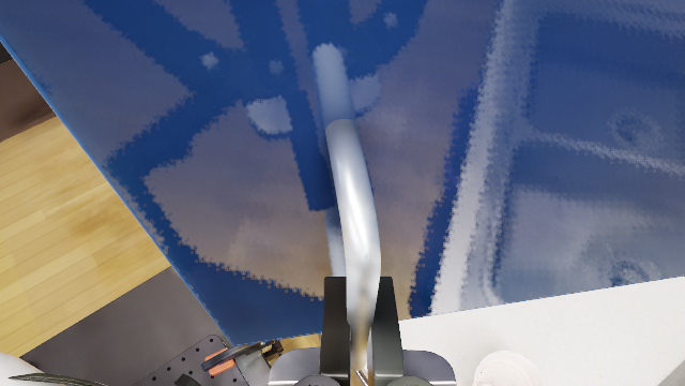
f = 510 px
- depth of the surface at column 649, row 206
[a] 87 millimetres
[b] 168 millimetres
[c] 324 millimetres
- b
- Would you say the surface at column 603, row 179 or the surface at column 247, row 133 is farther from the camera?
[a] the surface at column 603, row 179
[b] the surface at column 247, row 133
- a
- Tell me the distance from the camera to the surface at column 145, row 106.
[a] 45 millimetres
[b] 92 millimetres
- b
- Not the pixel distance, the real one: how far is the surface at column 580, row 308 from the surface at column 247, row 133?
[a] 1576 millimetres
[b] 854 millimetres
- b
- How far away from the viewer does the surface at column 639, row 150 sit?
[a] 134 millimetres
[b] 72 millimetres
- a
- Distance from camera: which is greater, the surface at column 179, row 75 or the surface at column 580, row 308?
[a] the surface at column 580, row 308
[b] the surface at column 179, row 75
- a
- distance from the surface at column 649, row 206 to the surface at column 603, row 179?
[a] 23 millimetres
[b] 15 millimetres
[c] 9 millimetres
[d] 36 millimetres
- d
